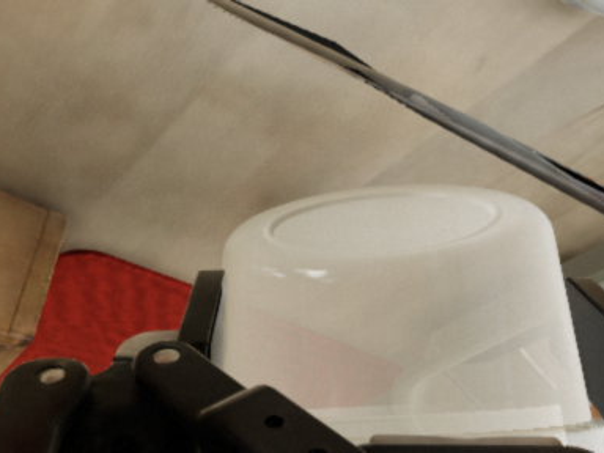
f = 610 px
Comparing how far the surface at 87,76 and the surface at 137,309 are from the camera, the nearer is the surface at 87,76.
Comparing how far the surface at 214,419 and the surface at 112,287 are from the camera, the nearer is the surface at 214,419.
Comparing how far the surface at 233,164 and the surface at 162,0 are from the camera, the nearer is the surface at 162,0.
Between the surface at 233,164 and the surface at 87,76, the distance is 0.053m.
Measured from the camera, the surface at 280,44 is 0.169m away.
